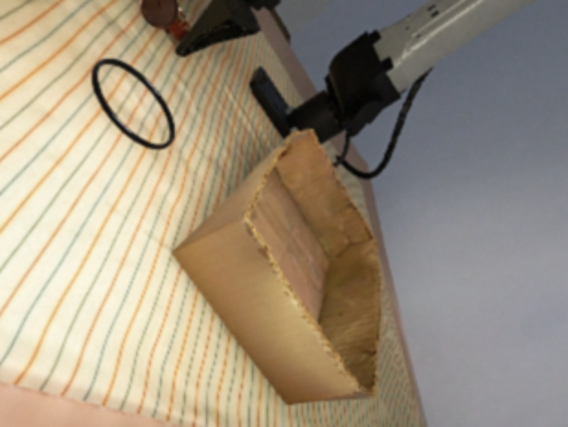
- How far does the brown cardboard box seen at [317, 315] lie from the point of view of this shot? Answer in a sentence.
- The brown cardboard box seen at [317, 315] sits about 380 mm away.
- For this image, determine the depth of the surface at [285, 227]. Answer in a sentence.
- It's roughly 410 mm from the lens.
- Taking the surface at [214, 282] as the closer one, how much farther is the surface at [300, 122]? Tell me briefly.
- by 304 mm
